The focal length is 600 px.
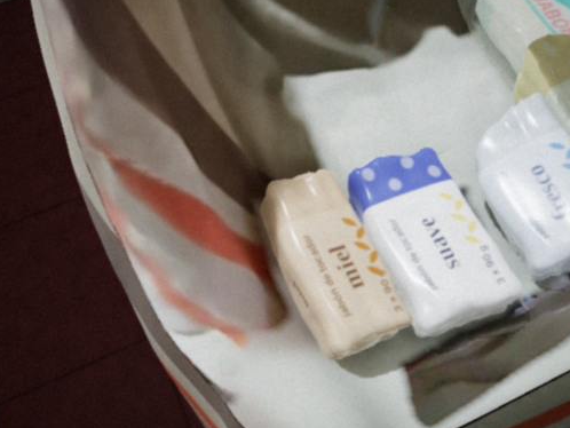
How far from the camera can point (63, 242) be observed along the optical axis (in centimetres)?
100.2

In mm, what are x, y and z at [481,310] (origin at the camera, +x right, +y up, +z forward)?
(97, -48, 295)

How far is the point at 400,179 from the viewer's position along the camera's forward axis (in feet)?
1.05

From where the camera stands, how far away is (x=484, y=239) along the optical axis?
0.30 m

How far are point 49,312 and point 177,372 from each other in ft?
2.47

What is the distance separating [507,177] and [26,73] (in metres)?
1.14

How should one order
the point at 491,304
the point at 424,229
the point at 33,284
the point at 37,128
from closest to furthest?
1. the point at 491,304
2. the point at 424,229
3. the point at 33,284
4. the point at 37,128

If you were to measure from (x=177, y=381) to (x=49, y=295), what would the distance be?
75.5cm

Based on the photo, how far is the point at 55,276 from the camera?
38.15 inches

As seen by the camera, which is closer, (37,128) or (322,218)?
(322,218)

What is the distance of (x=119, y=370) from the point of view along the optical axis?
0.88 meters

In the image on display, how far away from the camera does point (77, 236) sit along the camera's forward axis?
3.300 feet

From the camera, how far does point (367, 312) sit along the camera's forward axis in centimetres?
27.5

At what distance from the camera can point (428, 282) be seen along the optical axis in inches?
11.36

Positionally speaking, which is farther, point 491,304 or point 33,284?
point 33,284

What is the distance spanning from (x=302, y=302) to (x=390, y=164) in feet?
0.30

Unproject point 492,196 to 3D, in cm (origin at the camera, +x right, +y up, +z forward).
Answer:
(11.1, 0.9, 32.0)
